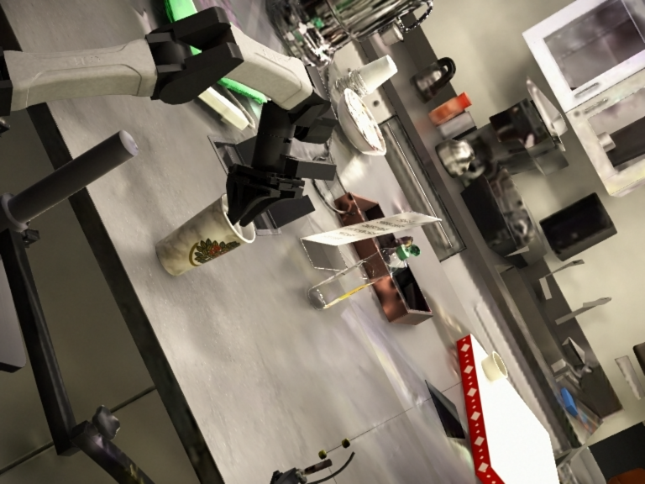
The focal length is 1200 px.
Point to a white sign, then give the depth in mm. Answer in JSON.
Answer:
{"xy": [321, 256], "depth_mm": 2638}

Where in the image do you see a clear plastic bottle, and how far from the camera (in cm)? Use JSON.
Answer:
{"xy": [334, 292], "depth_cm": 243.6}

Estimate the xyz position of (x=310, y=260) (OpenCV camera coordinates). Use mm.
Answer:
(-26, 39, 2568)

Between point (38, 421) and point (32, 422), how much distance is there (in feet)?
0.044

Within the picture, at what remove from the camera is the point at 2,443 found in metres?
2.323

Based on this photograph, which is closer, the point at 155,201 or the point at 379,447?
the point at 155,201

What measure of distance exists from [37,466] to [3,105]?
96.6 cm

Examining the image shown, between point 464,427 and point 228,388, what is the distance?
1.133 meters

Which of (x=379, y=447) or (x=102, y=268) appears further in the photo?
(x=379, y=447)

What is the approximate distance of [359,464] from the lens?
7.427ft

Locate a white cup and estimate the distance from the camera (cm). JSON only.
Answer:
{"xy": [204, 226], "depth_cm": 192.0}

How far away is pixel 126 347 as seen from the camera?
7.298 feet

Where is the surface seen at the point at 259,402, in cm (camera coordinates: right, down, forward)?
(-10.6, 27.0, 202.8)

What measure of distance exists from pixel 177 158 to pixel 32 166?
292mm

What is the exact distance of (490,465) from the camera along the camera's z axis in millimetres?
2822

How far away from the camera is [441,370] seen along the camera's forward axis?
3007 millimetres

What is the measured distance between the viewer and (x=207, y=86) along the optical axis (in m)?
1.652

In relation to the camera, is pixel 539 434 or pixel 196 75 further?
pixel 539 434

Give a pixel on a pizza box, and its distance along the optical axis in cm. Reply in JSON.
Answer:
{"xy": [494, 412], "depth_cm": 305.8}

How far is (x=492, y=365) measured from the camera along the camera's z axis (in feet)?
10.323

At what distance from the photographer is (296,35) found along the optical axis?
3.229 metres
